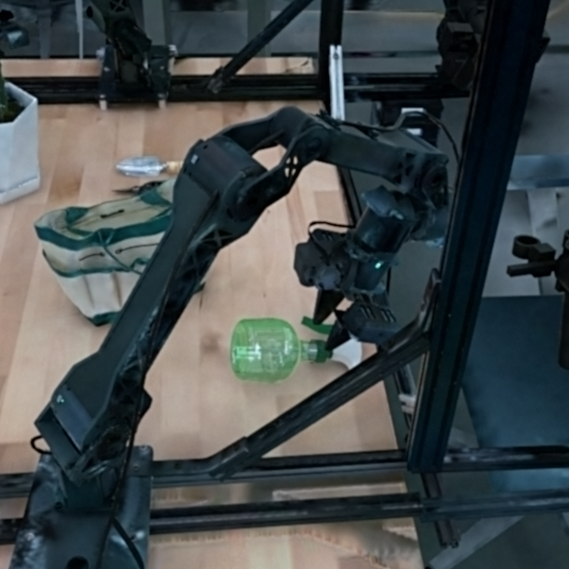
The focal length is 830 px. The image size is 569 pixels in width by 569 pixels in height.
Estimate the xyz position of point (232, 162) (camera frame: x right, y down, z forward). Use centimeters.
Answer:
(-4.6, -10.6, 73.0)

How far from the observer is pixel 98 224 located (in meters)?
1.134

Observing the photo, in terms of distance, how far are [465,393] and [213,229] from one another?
0.946m

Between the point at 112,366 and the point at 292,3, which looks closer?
the point at 112,366

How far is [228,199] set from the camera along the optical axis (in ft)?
2.377

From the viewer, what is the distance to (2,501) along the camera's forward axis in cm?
91.2

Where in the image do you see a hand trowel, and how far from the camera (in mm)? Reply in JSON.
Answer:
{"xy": [145, 162], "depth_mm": 1399}

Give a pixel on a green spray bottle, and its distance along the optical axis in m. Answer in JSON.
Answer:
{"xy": [252, 359], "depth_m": 0.986}

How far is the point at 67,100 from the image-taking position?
5.103ft

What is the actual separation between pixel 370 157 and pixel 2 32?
85.8cm

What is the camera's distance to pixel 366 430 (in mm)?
995

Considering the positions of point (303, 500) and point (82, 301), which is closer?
point (303, 500)

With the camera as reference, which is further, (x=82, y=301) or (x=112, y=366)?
(x=82, y=301)

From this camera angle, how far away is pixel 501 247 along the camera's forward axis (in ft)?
8.657

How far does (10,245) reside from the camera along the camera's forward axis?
124.4cm

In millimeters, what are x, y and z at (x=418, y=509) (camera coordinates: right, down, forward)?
(145, 244, 896)

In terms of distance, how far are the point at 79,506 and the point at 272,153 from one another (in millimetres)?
772

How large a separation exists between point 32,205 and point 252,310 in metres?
0.420

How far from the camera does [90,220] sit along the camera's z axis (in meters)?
1.124
